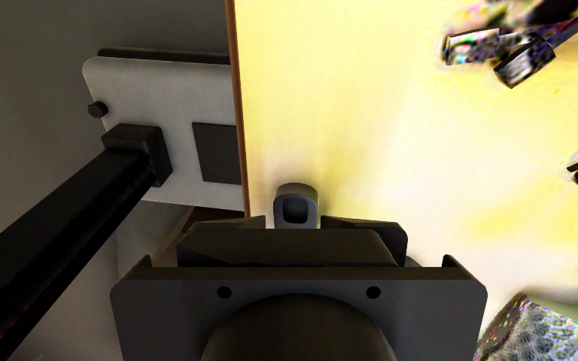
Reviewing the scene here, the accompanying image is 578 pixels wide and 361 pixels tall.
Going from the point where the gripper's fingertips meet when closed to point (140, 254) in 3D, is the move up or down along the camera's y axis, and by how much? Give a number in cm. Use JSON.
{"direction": "down", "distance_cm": 37.7}

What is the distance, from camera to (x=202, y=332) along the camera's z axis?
0.078 m

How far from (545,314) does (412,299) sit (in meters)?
0.194

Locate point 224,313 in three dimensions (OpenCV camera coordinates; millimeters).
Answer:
(-18, 37, 76)

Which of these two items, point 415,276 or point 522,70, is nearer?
point 415,276

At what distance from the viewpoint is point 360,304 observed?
76 mm

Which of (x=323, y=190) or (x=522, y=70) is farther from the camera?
(x=323, y=190)

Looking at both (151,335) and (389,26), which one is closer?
(151,335)

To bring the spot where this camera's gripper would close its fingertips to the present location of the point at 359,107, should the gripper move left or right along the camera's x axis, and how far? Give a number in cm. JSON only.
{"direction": "right", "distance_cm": 3.2}

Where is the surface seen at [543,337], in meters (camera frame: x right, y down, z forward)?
(0.178, 0.110, 0.195)

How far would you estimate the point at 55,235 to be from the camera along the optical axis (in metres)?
0.494

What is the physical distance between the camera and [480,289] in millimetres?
74

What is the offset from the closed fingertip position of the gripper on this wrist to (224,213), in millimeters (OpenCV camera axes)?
(-254, 99, 905)

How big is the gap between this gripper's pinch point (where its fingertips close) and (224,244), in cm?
9.1

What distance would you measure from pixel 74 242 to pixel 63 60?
27.73 inches

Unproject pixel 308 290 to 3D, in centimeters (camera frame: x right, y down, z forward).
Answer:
(0.5, 3.0, 7.4)

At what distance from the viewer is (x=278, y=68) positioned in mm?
129

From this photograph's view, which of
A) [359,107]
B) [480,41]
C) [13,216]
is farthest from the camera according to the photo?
[13,216]

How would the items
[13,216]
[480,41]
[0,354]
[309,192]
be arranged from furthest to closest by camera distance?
[13,216], [0,354], [309,192], [480,41]

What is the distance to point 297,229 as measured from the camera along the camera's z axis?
0.099 m

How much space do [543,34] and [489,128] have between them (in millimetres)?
41

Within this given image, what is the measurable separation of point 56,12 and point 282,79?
1063mm

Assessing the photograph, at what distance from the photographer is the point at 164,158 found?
79.8 cm

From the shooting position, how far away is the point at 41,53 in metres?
0.899

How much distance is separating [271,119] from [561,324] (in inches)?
9.32

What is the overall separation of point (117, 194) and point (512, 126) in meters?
0.718

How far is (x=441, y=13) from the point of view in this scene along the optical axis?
0.108 meters
